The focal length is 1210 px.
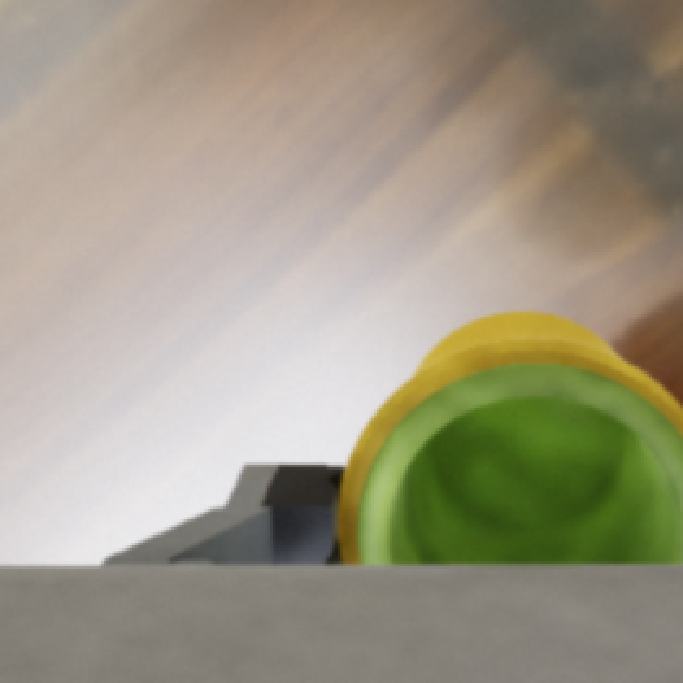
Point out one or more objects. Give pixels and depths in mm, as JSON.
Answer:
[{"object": "yellow stacking cup", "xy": [570, 346], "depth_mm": 170}]

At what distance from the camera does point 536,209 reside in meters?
0.260

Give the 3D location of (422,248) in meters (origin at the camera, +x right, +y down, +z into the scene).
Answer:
(0.018, -0.020, 0.265)

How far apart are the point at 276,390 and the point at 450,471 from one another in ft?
0.242

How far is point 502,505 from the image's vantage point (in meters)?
0.215

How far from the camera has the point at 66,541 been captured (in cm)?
29.5

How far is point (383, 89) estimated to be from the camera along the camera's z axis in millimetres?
255

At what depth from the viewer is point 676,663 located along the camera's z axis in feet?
0.376

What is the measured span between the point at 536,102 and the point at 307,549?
0.121m

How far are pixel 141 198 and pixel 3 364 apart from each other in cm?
4.9

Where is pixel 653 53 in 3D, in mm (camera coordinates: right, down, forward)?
(66, -61, 247)

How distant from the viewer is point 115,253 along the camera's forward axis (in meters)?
0.273

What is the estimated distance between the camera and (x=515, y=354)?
0.170m

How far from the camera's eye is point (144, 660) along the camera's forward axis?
12.0 cm
